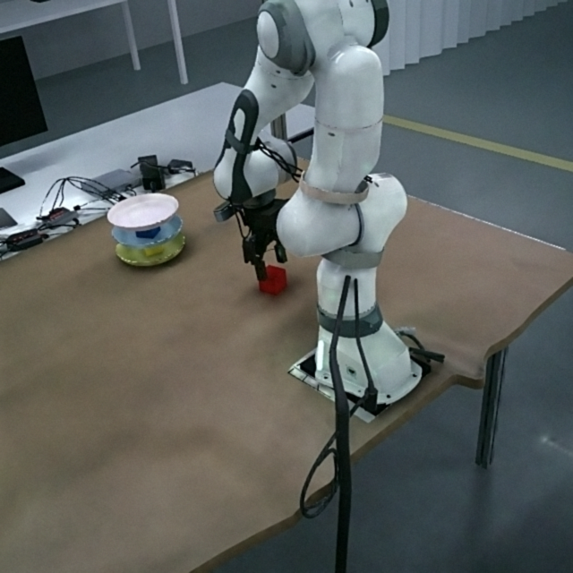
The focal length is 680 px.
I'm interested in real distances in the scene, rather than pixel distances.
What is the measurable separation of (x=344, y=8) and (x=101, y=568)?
0.937 meters

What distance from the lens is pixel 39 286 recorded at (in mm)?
1755

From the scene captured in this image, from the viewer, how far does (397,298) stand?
1.591 m

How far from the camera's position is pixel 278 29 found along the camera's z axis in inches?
39.62

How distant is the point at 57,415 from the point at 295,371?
483 mm

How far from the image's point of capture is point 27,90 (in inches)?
89.03

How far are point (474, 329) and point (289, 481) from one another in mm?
557

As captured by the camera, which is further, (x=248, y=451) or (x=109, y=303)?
(x=109, y=303)

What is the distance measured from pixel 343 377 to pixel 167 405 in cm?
35.2

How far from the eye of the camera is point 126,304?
1.655 meters

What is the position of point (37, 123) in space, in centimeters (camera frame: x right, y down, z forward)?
(-85.0, -55.7, 232.4)

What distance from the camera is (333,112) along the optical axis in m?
1.051

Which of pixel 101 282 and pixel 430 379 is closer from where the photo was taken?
pixel 430 379

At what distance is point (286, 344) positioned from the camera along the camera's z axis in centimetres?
148.3

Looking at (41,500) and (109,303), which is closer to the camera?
(41,500)

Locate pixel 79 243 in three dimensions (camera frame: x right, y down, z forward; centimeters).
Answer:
(-58.6, -12.3, 192.9)

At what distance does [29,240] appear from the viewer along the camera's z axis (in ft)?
6.387
